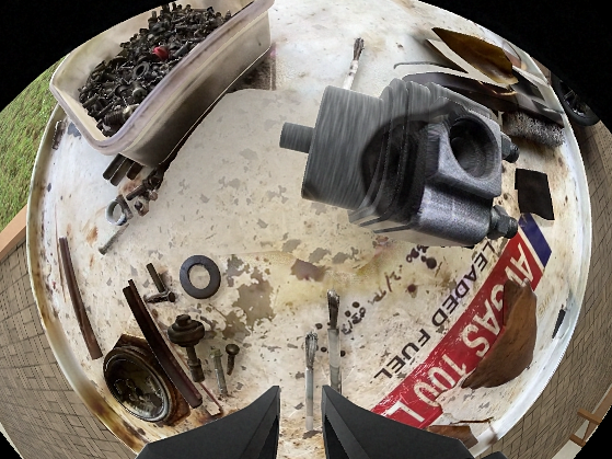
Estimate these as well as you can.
Estimate how far from the lens the thin reddish-brown tube at 74,291 is. I need it in cm.
Answer:
14.0
Estimate how far from the lens the dark reddish-brown bar at 150,334 is. I need it in cm.
Answer:
14.0
Estimate how far from the lens the brush at 358,47 is. I need it in cm.
Answer:
15.9
Estimate how far from the lens the spot at pixel 484,68 is. I need it in cm.
Answer:
14.6
Estimate how far from the lens the spot at pixel 263,27 is. I need it in cm.
Answer:
13.3
Estimate how far from the lens the spot at pixel 529,106 is. I need it in cm.
Answer:
14.8
